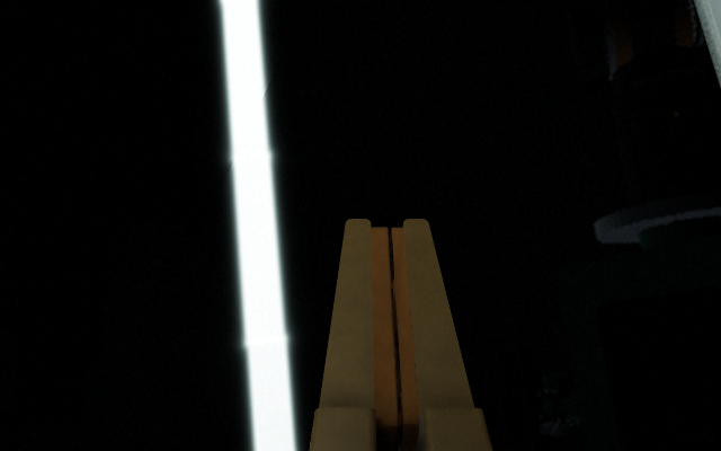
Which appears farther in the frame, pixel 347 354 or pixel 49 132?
pixel 49 132

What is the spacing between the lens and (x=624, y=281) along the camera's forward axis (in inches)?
3.93

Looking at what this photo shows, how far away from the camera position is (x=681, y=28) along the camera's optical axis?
112 mm

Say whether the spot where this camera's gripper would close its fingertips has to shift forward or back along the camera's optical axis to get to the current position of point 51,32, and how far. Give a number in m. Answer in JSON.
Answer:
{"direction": "forward", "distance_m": 0.019}

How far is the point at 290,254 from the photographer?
3.97 inches

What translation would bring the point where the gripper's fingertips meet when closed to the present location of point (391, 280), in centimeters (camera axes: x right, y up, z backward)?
(0.0, -0.5, 1.0)

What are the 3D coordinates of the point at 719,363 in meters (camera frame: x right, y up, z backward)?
(0.068, -0.026, -0.096)

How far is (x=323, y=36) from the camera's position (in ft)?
0.365

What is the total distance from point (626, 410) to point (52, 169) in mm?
122

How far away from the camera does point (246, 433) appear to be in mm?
94

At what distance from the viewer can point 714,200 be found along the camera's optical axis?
0.103 m

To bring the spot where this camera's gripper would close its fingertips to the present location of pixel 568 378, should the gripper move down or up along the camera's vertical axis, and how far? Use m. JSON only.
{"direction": "down", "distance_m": 0.024}

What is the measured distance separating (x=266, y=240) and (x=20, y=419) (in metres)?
0.055

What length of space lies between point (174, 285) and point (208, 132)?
0.032m

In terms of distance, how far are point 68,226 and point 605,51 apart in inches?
4.64

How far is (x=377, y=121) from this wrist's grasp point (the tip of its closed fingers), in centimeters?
3.0

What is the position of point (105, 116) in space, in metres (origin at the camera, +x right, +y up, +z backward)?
(-0.053, 0.023, -0.107)

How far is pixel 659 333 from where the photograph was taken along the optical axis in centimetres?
9.8

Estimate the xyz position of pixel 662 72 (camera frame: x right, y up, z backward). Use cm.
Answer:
(6.5, 3.3, -10.9)

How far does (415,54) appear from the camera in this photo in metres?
0.110

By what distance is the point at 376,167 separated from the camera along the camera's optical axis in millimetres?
105

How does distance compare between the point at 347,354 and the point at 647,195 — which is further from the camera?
the point at 647,195

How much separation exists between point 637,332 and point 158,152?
0.101 m

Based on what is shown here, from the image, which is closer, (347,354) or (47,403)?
(347,354)

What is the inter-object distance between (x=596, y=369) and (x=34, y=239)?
0.367 ft
